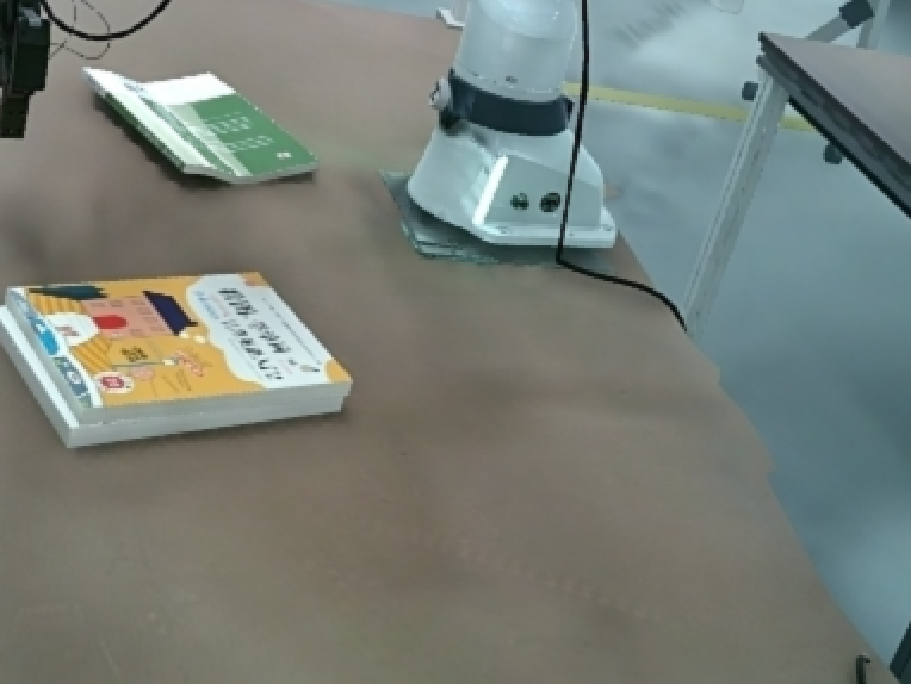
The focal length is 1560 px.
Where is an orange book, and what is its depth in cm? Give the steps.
Pixel: (149, 337)
Endpoints: (36, 357), (317, 338)
Size in pixels = √((317 - 36)² + (357 - 338)²) = 282 px
Actual size ≈ 23.5 cm
Distance from the camera = focal length · actual size / size in pixels = 1560 · 23.5 / 282 = 130.0 cm
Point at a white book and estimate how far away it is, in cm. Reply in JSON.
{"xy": [98, 432], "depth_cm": 114.2}
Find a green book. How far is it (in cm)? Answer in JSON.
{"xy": [215, 139], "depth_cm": 167.5}
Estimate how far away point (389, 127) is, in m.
1.85
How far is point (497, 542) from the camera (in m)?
1.15
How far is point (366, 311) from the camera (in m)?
1.42
